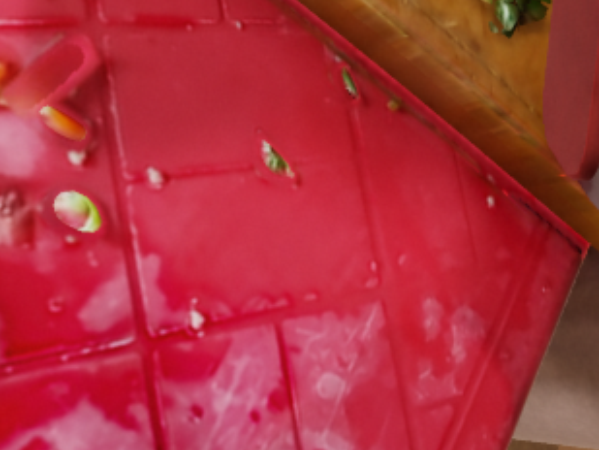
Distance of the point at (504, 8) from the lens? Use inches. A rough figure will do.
About 12 inches.
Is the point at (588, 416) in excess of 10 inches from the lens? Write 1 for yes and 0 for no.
1
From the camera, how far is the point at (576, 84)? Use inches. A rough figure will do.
About 5 inches.
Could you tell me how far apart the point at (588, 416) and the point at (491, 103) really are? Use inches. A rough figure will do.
About 12 inches.
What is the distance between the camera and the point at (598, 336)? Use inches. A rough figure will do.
About 20 inches.
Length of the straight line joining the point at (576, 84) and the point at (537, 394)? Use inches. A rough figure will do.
About 19 inches.
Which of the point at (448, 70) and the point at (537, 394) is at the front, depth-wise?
The point at (448, 70).
